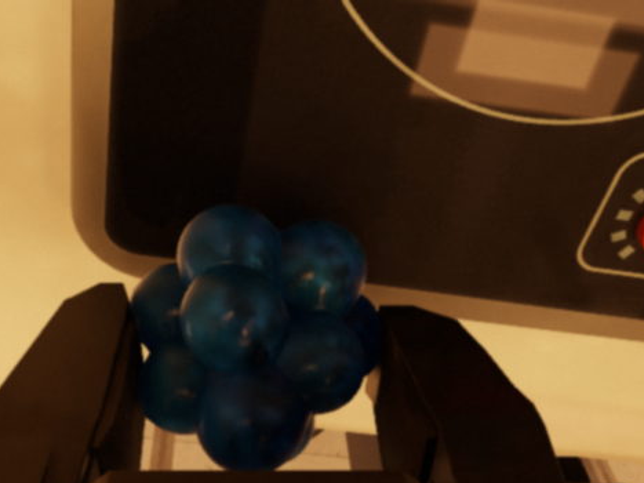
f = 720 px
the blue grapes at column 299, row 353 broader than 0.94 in yes
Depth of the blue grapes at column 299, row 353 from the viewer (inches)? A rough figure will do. 4 in
